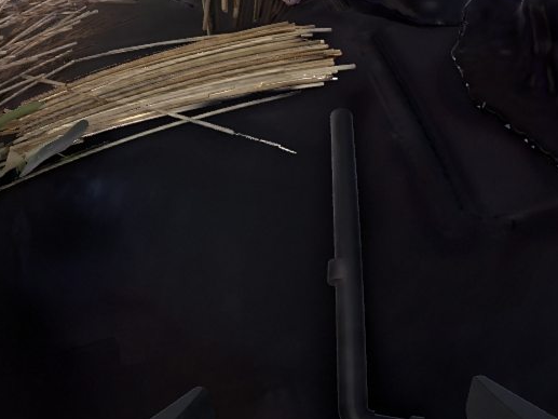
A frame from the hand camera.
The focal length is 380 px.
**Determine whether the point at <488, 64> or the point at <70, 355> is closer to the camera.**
I'd say the point at <70, 355>.

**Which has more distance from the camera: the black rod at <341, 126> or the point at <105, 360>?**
That would be the black rod at <341, 126>.

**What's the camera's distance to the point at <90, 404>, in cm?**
The camera is 16.1 cm from the point at <90, 404>.

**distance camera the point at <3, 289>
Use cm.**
Roughly 20.3 cm from the viewpoint.

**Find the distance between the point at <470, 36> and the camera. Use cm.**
It's about 24.2 cm away.

